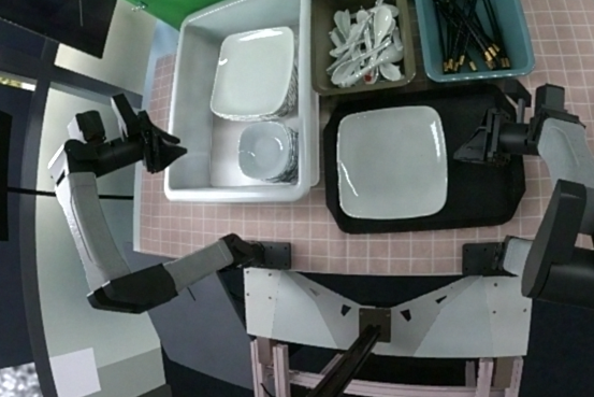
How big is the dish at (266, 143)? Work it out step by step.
Actual size: about 12.7 cm
Opposite edges: (263, 121), (263, 179)
Size in the image = 179 - 121 = 58 px
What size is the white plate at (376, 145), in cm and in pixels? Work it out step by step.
Actual size: about 24.0 cm
Opposite edges: (392, 107), (392, 218)
Size in the image = 218 - 107 = 111 px
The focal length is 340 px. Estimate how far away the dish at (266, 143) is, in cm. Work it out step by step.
Distance = focal length * actual size / size in the image = 340 * 12.7 / 58 = 74.4 cm
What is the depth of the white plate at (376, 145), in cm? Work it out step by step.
Distance = focal length * actual size / size in the image = 340 * 24.0 / 111 = 73.5 cm
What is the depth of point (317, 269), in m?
0.772
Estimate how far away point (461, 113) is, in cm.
69.4
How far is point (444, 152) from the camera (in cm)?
67.9
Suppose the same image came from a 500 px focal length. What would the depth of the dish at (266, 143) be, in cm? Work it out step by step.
Distance = focal length * actual size / size in the image = 500 * 12.7 / 58 = 109.5 cm
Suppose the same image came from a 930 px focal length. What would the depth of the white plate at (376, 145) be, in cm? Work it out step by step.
Distance = focal length * actual size / size in the image = 930 * 24.0 / 111 = 201.1 cm
